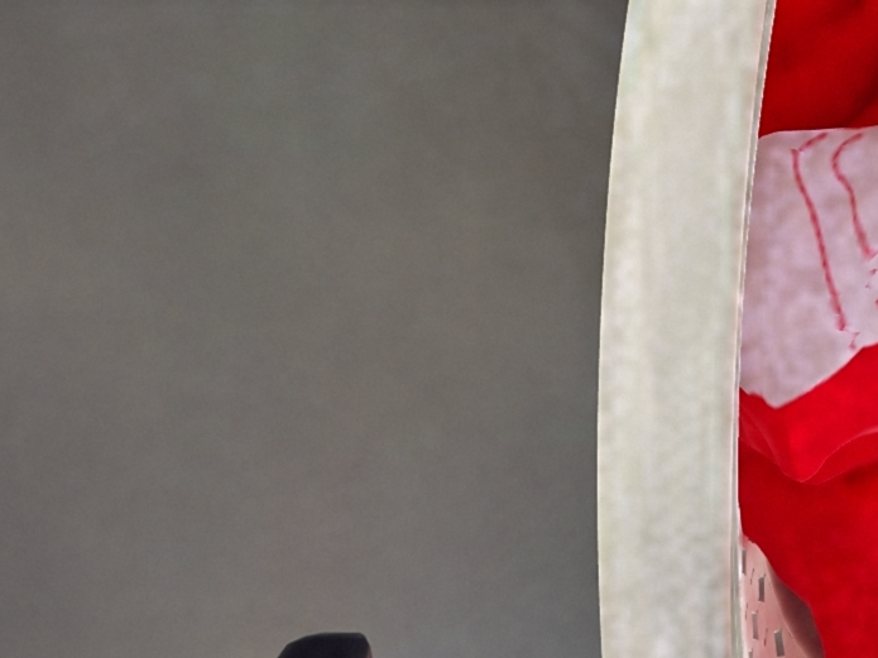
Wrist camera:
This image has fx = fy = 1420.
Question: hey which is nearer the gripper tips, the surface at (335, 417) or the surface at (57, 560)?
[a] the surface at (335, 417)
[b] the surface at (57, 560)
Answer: [a] the surface at (335, 417)

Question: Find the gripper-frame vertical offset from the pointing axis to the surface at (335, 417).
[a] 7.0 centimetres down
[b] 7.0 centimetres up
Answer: [a] 7.0 centimetres down

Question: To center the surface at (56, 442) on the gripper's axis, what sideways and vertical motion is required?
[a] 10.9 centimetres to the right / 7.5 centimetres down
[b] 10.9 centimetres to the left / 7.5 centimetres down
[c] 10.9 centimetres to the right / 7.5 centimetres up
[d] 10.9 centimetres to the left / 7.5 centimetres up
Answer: [b] 10.9 centimetres to the left / 7.5 centimetres down

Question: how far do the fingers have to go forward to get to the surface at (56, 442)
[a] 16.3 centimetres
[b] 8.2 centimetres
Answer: [a] 16.3 centimetres

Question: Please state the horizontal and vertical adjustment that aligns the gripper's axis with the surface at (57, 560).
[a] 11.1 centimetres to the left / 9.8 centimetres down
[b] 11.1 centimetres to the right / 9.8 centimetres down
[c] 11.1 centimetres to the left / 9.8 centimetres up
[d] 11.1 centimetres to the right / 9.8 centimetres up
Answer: [a] 11.1 centimetres to the left / 9.8 centimetres down

